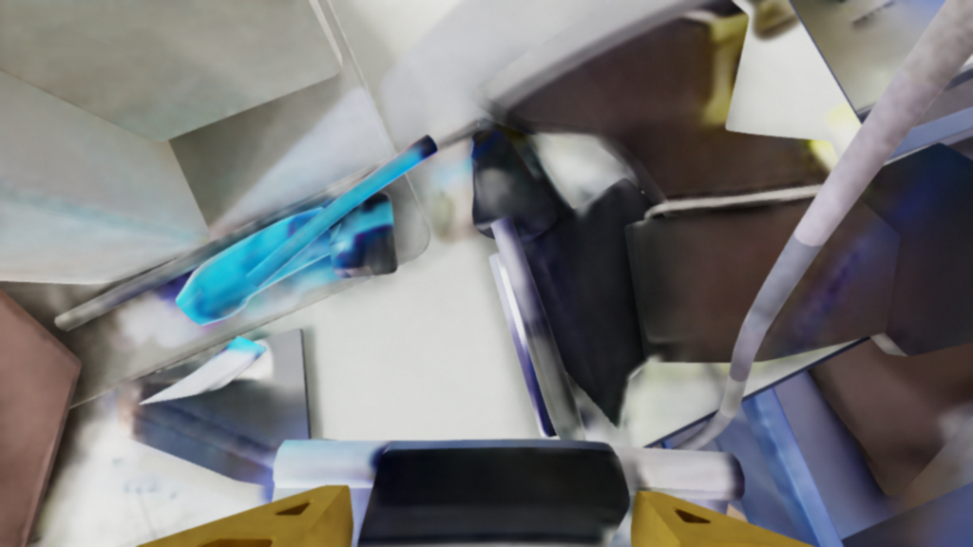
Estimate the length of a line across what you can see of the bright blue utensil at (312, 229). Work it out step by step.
True size ≈ 11.2 cm
Opposite edges: (183, 311), (436, 151)
Size in the image = sqrt((436 - 183)^2 + (311 - 151)^2) = 299 px
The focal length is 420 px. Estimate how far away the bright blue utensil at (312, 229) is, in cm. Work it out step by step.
Depth = focal length * true size / size in the image = 420 * 11.2 / 299 = 15.7 cm
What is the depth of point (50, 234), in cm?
11.8
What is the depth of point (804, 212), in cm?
17.4
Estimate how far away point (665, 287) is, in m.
0.170
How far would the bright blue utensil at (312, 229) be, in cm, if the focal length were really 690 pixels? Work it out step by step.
Depth = focal length * true size / size in the image = 690 * 11.2 / 299 = 25.8 cm
